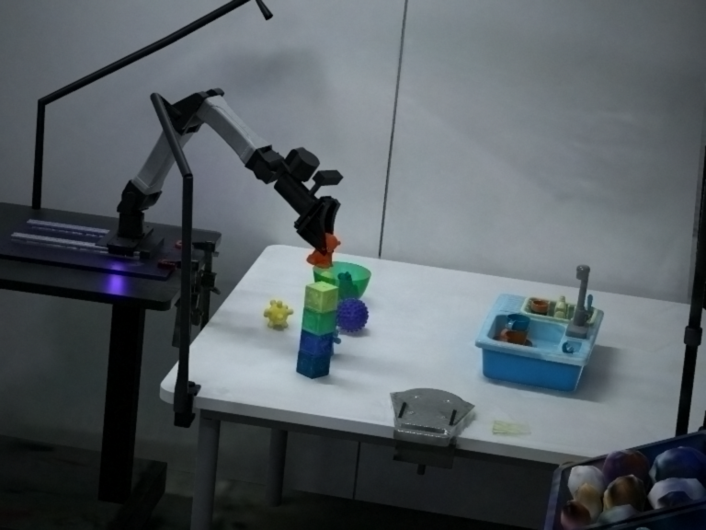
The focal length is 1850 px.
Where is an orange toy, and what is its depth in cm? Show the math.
Pixel: (317, 261)
Opposite edges: (316, 266), (337, 239)
Size in the image = √((337 - 316)² + (266 - 239)²) = 34 px
True size ≈ 7.9 cm
Depth = focal length × true size / size in the image = 1850 × 7.9 / 34 = 429.9 cm
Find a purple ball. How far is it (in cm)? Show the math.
Pixel: (353, 321)
Opposite edges: (352, 298), (352, 332)
Size in the image = 332 - 298 = 34 px
True size ≈ 8.3 cm
Depth = focal length × true size / size in the image = 1850 × 8.3 / 34 = 451.6 cm
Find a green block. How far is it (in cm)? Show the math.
Pixel: (311, 321)
Opposite edges: (302, 320), (335, 323)
Size in the image = √((335 - 302)² + (323 - 320)²) = 33 px
True size ≈ 7.5 cm
Depth = focal length × true size / size in the image = 1850 × 7.5 / 33 = 420.5 cm
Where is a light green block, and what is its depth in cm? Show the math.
Pixel: (317, 293)
Opposite edges: (304, 297), (338, 297)
Size in the image = 338 - 304 = 34 px
True size ≈ 7.6 cm
Depth = focal length × true size / size in the image = 1850 × 7.6 / 34 = 413.5 cm
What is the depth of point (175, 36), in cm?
495.9
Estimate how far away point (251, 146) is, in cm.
433.2
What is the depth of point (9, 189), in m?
5.313
